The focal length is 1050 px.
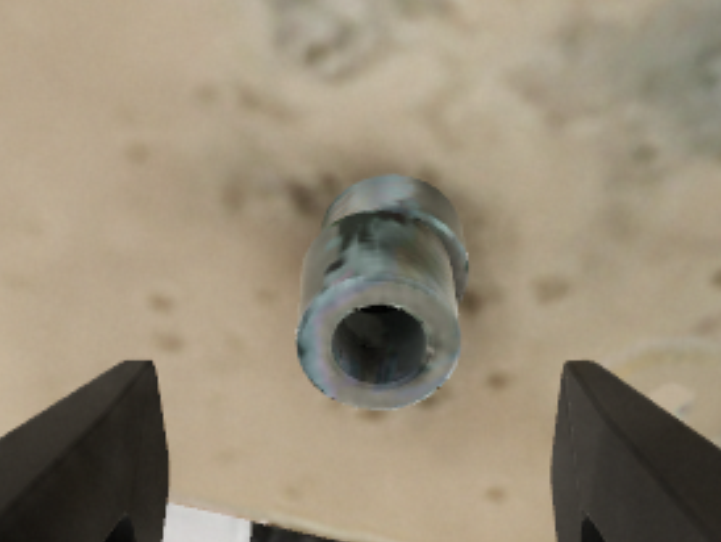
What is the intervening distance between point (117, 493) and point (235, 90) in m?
0.068

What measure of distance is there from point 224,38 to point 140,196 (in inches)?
0.98

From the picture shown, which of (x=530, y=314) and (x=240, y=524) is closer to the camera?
(x=530, y=314)

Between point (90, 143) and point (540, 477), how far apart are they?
87 mm

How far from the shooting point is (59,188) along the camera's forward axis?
142mm

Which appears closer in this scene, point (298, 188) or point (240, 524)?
point (298, 188)

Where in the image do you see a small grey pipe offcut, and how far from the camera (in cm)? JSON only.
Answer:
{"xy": [403, 188], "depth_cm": 13.8}

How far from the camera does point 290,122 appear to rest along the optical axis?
0.139m

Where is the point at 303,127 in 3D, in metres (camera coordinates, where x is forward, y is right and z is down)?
(0.139, -0.007, -0.019)

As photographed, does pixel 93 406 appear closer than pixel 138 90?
Yes

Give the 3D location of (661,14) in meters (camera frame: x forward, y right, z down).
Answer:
(0.131, 0.037, -0.031)

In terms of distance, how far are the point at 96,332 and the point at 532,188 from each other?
0.066 meters

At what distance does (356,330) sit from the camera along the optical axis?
134mm

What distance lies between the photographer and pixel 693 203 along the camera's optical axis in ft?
0.471

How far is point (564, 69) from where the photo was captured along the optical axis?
13.5cm

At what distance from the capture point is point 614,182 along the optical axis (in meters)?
0.142

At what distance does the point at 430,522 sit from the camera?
17.4 centimetres

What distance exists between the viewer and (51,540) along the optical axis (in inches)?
2.65
